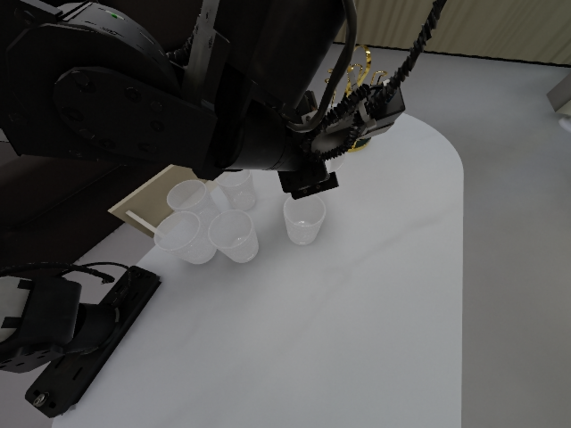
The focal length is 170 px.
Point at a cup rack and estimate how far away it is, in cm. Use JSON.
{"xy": [368, 59], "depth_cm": 40.4}
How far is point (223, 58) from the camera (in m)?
0.084
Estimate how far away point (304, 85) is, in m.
0.112
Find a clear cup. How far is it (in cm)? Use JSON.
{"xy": [195, 248], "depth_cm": 29.9}
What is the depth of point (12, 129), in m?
0.067
